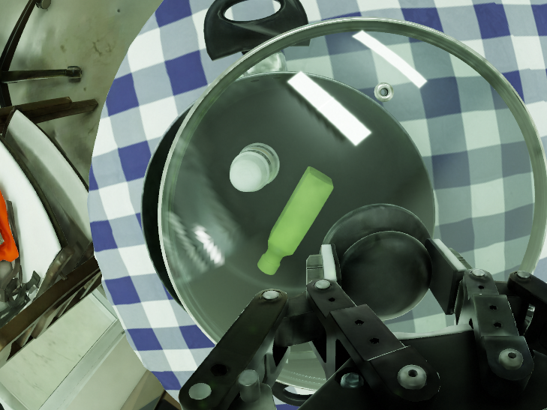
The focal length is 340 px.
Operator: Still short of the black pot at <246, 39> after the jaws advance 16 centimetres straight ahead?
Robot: No.
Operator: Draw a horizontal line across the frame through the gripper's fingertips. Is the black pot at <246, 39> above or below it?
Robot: In the frame, the black pot at <246, 39> is above the gripper's fingertips.
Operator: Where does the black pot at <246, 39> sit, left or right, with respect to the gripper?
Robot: Should be left.
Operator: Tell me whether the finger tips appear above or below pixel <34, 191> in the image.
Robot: The finger tips appear below pixel <34, 191> in the image.
